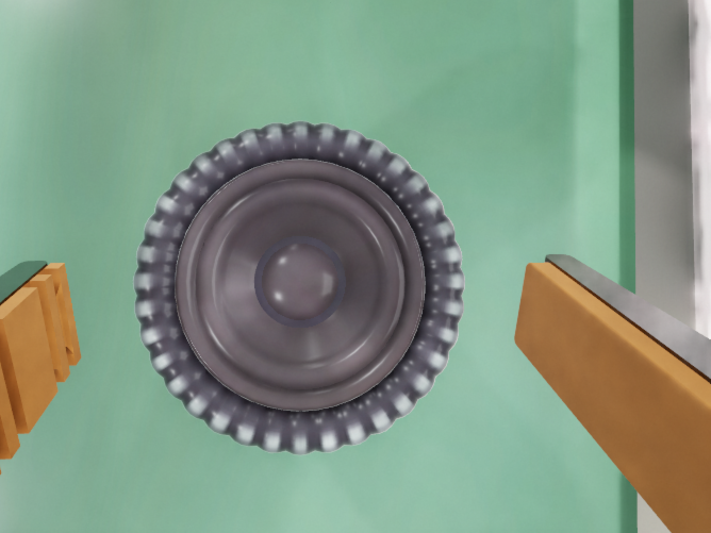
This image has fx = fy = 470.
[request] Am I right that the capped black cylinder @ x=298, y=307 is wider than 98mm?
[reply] No
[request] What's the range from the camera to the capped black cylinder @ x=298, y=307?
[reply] About 8.8cm
